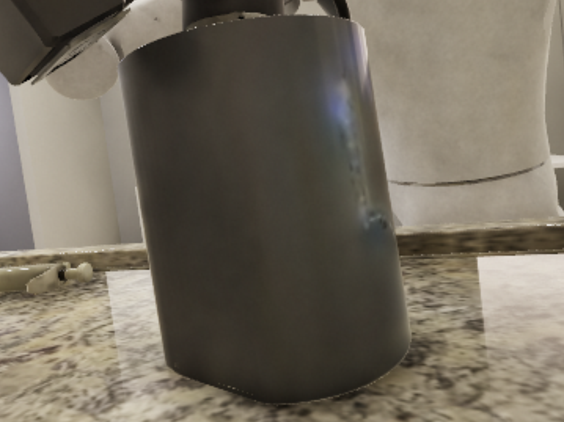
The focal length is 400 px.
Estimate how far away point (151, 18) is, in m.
0.552
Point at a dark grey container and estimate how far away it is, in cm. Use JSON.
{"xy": [310, 250], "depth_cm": 16.3}
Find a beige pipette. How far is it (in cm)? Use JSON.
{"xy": [16, 283], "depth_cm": 39.5}
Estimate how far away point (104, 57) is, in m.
0.535
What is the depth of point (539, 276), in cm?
26.6
